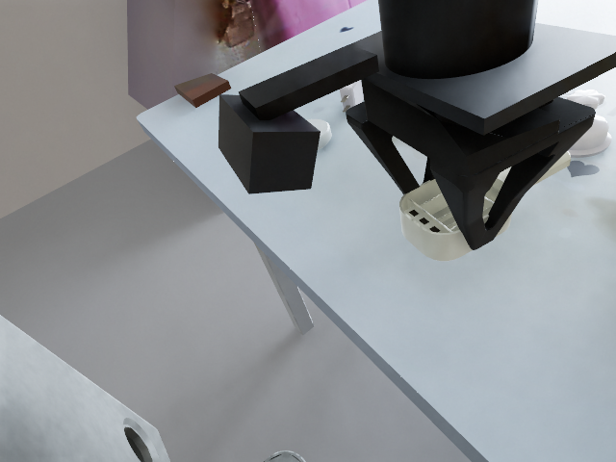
<question>Distance from the spot at pixel (x=484, y=228) to the spot at pixel (x=257, y=174)?
a. 12.6 centimeters
b. 23.1 centimeters</question>
<answer>a</answer>
<question>Estimate depth: the spot at pixel (x=408, y=179).
a. 13.9 centimeters
b. 22.2 centimeters
c. 8.7 centimeters</question>
<answer>b</answer>
<question>Between the spot at pixel (x=424, y=218) and the spot at pixel (x=257, y=174), which is further from where the shot was taken?
a. the spot at pixel (x=424, y=218)
b. the spot at pixel (x=257, y=174)</question>
<answer>a</answer>
<question>I'd like the distance from the camera to the spot at pixel (x=20, y=403).
a. 17.8 centimeters
b. 9.1 centimeters
c. 12.7 centimeters</question>
<answer>c</answer>
<question>the spot at pixel (x=115, y=426) further than 35 centimeters from cam
a. No
b. Yes</question>
<answer>a</answer>
<question>How much more remote from the camera is the spot at pixel (x=484, y=228) than the spot at pixel (x=233, y=101)?
a. 8.8 centimeters
b. 2.7 centimeters
c. 4.9 centimeters</question>
<answer>c</answer>
<question>Let me check the distance from the spot at pixel (x=424, y=218) to the spot at pixel (x=20, y=403).
a. 12.1 centimeters
b. 4.7 centimeters
c. 7.5 centimeters
d. 19.4 centimeters</question>
<answer>d</answer>
